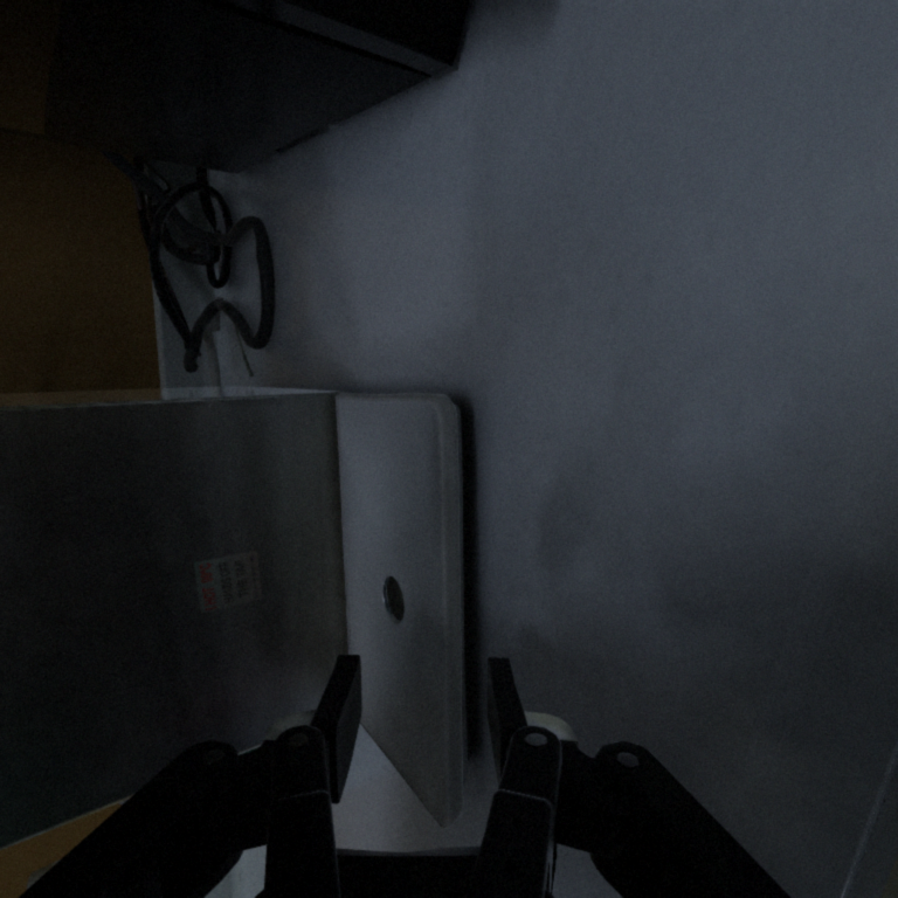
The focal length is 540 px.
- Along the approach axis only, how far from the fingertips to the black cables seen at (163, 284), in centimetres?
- 25.7 cm
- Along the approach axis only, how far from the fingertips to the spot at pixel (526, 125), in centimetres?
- 3.2 cm
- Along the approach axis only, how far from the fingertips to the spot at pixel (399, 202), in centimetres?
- 10.1 cm
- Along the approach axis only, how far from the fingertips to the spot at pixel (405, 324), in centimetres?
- 9.9 cm
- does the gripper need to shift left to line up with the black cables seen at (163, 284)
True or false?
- true
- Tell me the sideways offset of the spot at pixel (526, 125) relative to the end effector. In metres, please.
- 0.033 m right
